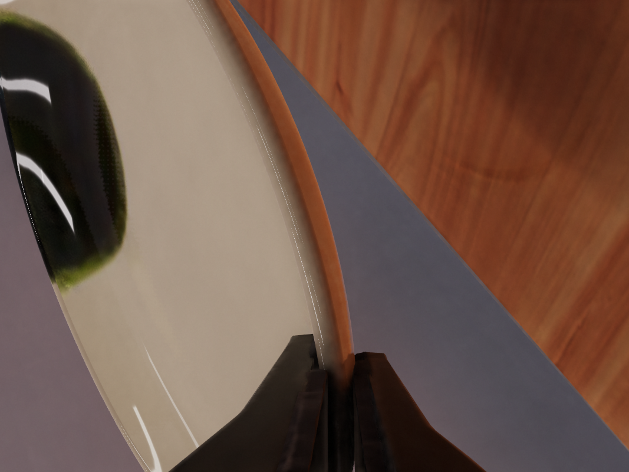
Operator: Camera distance of the point at column 547, row 279? Answer in a sentence.
Robot: The point at column 547, row 279 sits about 35.1 centimeters away.
Operator: How far into the scene is the point at column 555, row 272, counting from the camera? Tell me briefly.
Robot: Around 34.5 centimeters.
Operator: How far into the scene is the point at column 339, row 202, counting from the camera? Tell me briefly.
Robot: About 52.4 centimeters.
Operator: Can you measure the point at column 196, row 74 to the point at column 149, row 121? Tell me briefly.
Robot: ~3.1 centimeters
Operator: i need the depth for the point at column 473, row 50
Tell me briefly.
Robot: About 33.9 centimeters from the camera.
Operator: In this picture, how far from the camera is the point at column 149, row 121? Answer in a sentence.
Robot: It's roughly 19.5 centimeters from the lens.
